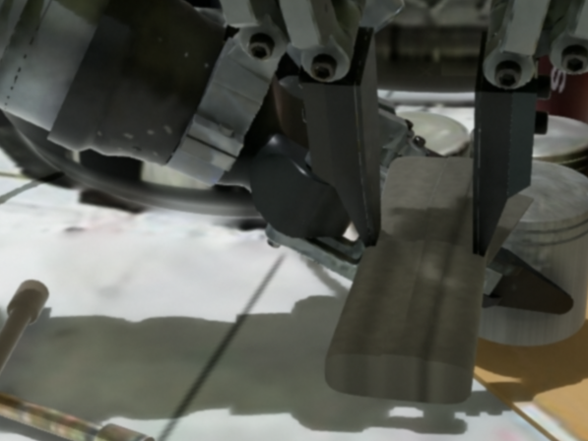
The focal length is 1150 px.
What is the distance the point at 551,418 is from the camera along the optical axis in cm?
42.1

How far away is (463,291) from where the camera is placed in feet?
0.846

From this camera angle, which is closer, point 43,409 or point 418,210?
point 418,210

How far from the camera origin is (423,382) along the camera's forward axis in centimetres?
23.6

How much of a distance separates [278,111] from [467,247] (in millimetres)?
147

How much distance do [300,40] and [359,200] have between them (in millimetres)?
54

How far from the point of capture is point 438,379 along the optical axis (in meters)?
0.235

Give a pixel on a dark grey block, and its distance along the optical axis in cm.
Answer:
[425, 216], 28.9 cm

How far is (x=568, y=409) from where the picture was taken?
425mm

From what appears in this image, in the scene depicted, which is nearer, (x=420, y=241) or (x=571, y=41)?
(x=571, y=41)

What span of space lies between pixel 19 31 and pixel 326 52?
17.7cm

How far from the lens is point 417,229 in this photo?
11.19 inches

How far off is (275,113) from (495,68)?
0.186 m

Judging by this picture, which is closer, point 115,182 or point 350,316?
point 350,316

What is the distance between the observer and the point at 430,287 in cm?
25.8

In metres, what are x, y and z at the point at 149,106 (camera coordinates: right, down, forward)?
(-0.049, -0.039, 0.389)

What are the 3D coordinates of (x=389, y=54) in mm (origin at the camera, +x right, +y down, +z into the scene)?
(56, -98, 676)

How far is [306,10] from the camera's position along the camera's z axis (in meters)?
0.215
